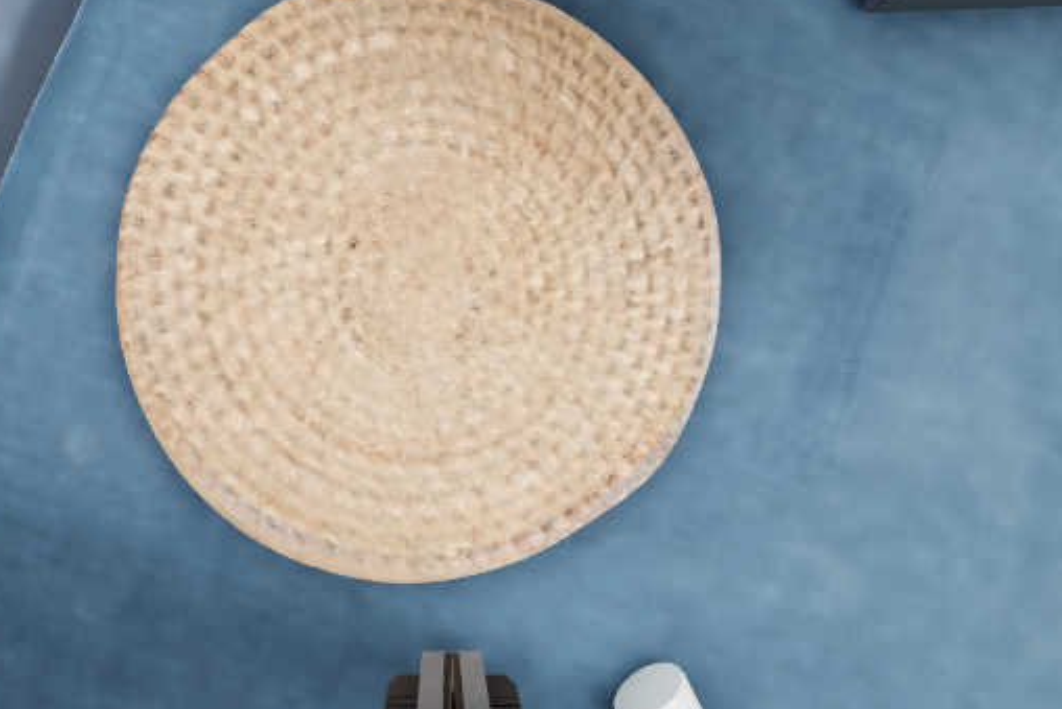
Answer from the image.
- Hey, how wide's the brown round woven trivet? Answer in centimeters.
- 15.6 cm
